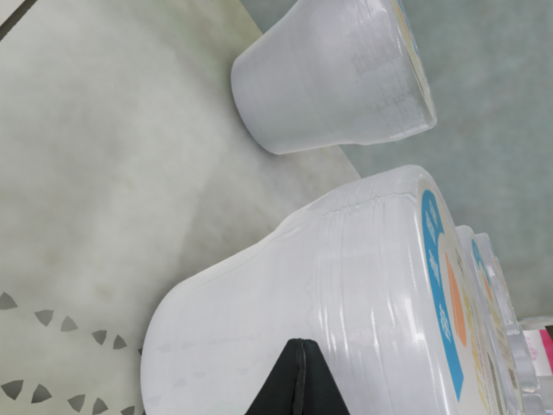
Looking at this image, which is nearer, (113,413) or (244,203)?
(113,413)

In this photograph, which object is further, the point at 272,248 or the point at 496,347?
the point at 496,347

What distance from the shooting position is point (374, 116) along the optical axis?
265 millimetres

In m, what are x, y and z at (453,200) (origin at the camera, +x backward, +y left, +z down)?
(-0.636, -0.295, -0.013)

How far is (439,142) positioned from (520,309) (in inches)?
27.54

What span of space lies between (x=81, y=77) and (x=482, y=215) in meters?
0.663

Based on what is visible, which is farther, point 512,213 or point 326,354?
point 512,213

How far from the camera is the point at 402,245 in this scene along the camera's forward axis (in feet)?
0.346

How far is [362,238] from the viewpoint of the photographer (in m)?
0.115

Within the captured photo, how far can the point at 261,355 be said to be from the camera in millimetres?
120

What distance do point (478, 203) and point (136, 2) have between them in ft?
1.951

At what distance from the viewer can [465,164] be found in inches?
22.29

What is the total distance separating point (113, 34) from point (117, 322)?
15.9 cm

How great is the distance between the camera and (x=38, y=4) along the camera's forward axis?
18.2cm

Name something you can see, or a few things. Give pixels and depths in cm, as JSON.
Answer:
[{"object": "white round tub pack", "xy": [326, 63], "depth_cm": 25.4}]

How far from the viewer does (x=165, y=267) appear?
0.674ft

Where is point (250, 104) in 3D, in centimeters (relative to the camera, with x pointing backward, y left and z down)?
(-30.5, 2.1, -8.3)

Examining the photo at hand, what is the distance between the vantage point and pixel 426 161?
56.7 cm
